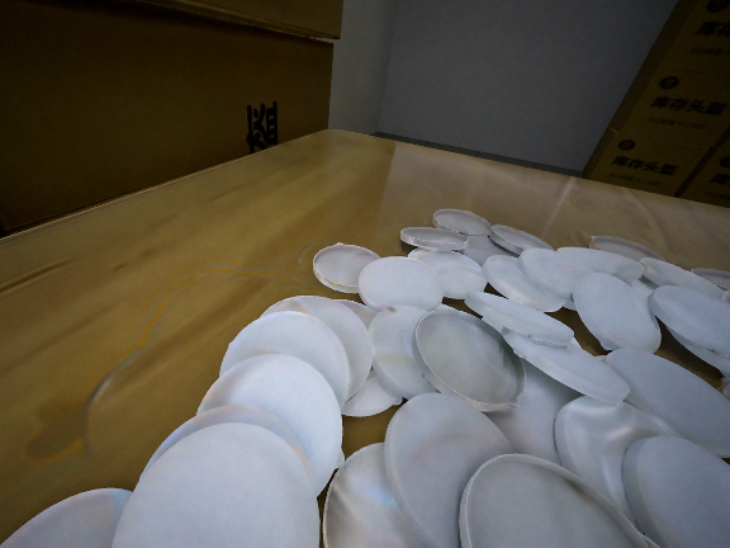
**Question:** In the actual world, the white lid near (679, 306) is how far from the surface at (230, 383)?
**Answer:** 266 millimetres

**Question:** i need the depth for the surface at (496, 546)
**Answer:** 99 millimetres

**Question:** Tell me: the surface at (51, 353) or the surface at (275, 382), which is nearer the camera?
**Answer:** the surface at (275, 382)

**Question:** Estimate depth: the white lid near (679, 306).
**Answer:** 220 millimetres

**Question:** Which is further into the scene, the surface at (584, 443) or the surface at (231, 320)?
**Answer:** the surface at (231, 320)

